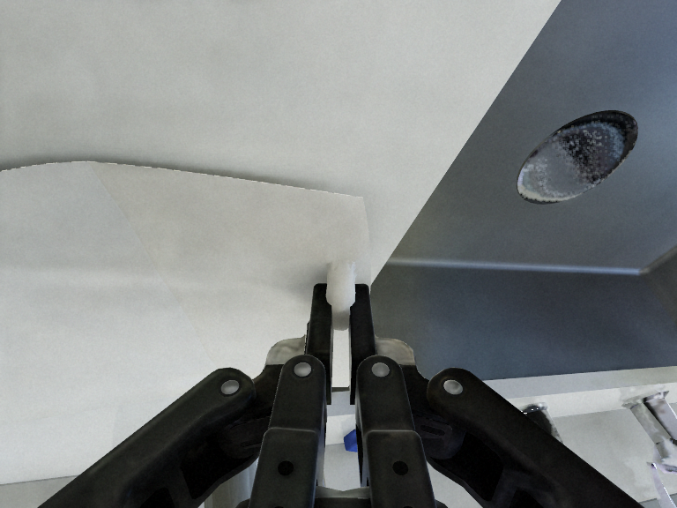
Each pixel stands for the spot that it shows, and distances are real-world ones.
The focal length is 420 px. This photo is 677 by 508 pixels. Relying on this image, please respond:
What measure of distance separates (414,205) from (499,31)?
6.2cm

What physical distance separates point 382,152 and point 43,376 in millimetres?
185

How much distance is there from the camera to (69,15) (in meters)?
0.086

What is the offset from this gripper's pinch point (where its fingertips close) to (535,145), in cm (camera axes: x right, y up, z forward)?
(17.5, 11.6, 22.0)

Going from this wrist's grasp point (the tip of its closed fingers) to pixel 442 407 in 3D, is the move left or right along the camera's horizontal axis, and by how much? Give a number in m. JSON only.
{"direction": "right", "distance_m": 0.025}

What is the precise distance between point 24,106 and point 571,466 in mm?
147

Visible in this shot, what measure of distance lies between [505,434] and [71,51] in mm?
128

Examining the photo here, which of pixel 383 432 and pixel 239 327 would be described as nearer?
pixel 383 432

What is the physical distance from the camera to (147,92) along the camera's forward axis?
101mm

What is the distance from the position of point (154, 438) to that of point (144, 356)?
4.50 inches

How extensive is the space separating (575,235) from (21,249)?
544 mm

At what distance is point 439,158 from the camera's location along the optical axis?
5.39 inches

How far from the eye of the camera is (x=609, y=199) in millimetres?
466

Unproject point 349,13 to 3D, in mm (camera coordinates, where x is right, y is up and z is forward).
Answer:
(2, 55, 96)

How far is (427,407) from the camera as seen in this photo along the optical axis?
0.355 feet

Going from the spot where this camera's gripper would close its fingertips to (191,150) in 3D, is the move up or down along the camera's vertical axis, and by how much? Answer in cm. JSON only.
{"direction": "up", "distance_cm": 4.7}

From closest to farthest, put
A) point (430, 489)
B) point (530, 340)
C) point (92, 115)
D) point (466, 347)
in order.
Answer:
1. point (430, 489)
2. point (92, 115)
3. point (466, 347)
4. point (530, 340)

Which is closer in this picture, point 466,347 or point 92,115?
point 92,115

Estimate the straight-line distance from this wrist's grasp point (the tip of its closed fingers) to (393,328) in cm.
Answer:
27.7

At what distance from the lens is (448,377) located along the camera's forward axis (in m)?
0.110

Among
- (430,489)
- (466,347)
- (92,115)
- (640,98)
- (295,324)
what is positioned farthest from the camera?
(466,347)

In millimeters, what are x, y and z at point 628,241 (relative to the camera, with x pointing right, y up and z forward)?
(378, 17, 549)

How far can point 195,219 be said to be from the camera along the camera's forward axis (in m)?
0.126

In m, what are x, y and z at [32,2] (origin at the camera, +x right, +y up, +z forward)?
(-0.060, 0.049, 0.083)

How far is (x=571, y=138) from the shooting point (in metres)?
0.377

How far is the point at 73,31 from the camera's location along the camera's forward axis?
0.088m

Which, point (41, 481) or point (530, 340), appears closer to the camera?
point (41, 481)
